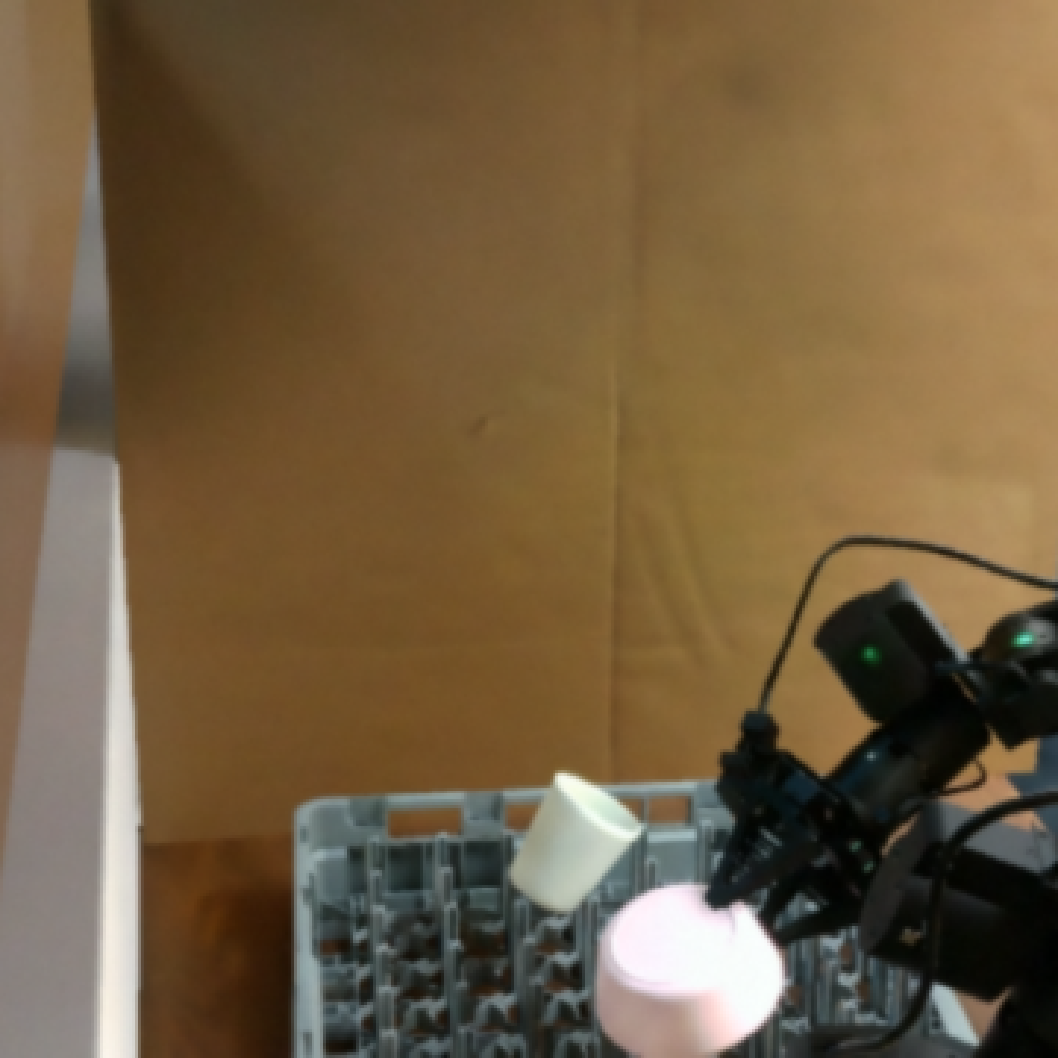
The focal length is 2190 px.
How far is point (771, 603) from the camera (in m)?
1.925
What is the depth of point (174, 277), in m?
1.705
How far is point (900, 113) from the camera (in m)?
1.776
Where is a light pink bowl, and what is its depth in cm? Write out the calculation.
Location: (671, 977)
Opposite edges: (597, 971), (781, 971)
Span in the image = 781 - 597 = 184 px
True span ≈ 11.4 cm
Distance from the camera = focal length × true span / span in the image = 2190 × 11.4 / 184 = 135.7 cm
